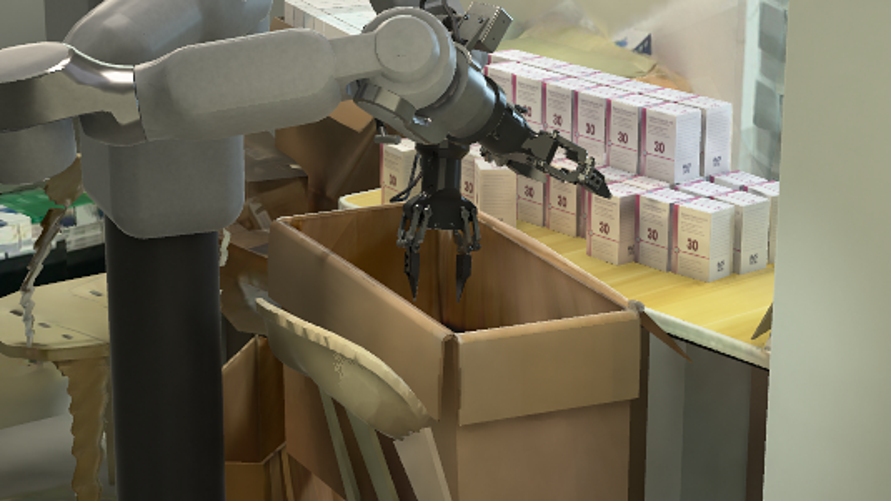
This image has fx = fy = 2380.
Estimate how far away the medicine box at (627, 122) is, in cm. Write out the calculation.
Real span ≈ 10.5 cm
Endpoints: (614, 167), (636, 93)
Span in pixels = √((636 − 614)² + (167 − 93)²) = 77 px
Depth = focal length × real span / span in pixels = 2380 × 10.5 / 77 = 324.5 cm
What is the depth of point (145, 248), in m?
2.679
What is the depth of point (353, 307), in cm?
285.1
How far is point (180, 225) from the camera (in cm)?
264.5
